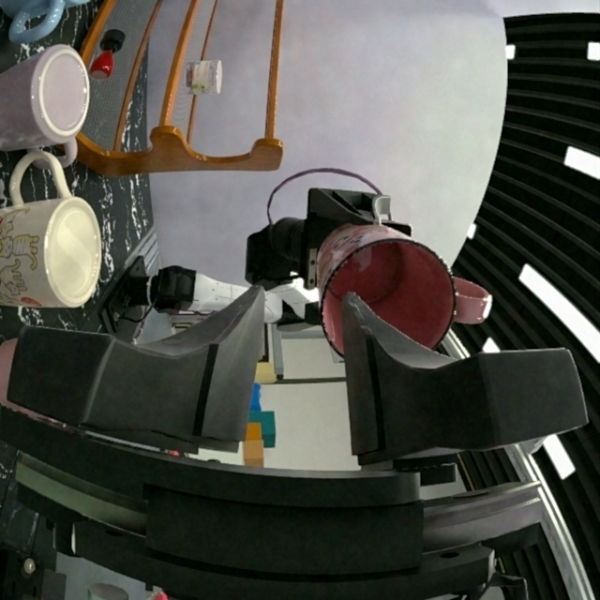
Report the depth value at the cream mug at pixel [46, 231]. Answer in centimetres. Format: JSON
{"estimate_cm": 17.3}
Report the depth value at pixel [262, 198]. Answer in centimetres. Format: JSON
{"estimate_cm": 72.7}
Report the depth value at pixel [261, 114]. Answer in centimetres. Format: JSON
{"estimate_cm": 60.4}
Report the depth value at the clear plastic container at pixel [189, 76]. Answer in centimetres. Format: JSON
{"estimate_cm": 33.2}
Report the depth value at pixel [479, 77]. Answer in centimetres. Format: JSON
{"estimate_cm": 54.2}
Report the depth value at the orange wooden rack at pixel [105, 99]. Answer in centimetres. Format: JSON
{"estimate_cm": 33.3}
